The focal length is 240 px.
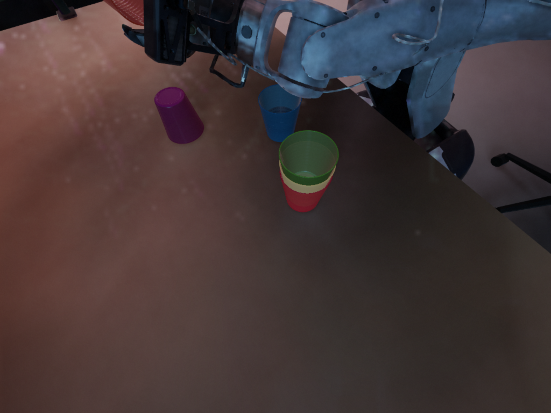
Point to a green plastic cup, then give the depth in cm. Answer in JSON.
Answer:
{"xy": [306, 159], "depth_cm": 36.8}

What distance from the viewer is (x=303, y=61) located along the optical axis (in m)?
0.288

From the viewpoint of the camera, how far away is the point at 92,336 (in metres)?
0.328

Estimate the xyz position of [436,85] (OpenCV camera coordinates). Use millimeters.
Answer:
(387, -292, 568)

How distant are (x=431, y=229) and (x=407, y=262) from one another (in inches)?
2.93

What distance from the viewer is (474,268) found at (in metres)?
0.354

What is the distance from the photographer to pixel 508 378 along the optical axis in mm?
292

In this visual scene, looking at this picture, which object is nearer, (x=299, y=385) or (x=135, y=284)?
(x=299, y=385)

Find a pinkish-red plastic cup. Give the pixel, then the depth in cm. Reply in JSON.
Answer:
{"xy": [298, 203], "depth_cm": 36.7}

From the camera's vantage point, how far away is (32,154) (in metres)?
0.484

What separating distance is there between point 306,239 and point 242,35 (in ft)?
0.961

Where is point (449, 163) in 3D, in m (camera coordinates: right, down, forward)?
(0.667, -0.166, 0.906)

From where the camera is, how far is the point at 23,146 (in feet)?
1.625

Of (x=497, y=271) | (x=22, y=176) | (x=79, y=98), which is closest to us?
(x=497, y=271)

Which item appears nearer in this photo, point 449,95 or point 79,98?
point 79,98

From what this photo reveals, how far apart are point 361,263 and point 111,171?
1.589ft

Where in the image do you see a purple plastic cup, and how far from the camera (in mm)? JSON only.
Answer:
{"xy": [172, 101], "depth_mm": 422}

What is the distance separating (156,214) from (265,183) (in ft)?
0.646

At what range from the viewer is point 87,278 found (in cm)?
36.5

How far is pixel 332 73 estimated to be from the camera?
0.296 m
